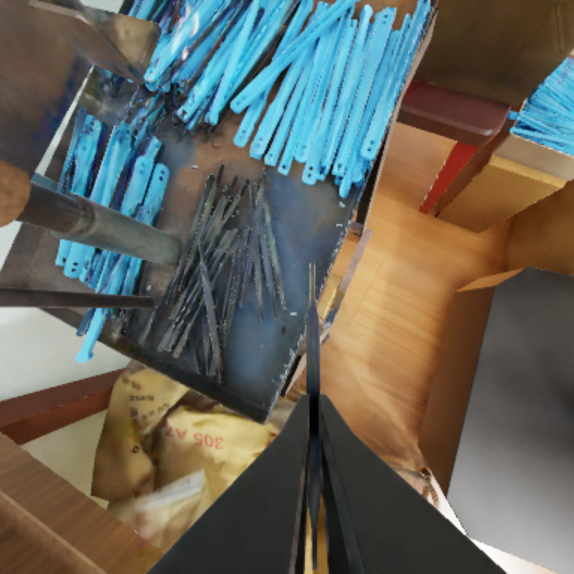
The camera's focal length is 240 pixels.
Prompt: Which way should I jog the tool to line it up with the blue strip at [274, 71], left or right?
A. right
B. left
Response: B.

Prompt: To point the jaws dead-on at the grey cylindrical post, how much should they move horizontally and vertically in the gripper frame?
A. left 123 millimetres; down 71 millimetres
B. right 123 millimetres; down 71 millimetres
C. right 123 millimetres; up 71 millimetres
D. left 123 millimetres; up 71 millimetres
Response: D.

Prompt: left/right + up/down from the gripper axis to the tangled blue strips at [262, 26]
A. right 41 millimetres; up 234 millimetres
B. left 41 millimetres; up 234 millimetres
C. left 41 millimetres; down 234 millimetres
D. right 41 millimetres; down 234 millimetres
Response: B.

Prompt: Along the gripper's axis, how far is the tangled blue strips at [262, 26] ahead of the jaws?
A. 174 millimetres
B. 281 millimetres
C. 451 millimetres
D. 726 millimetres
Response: A.

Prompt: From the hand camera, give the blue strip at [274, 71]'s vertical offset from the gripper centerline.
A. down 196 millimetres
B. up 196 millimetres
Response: B.

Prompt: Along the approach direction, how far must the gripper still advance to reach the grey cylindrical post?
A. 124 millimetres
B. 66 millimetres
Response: B.

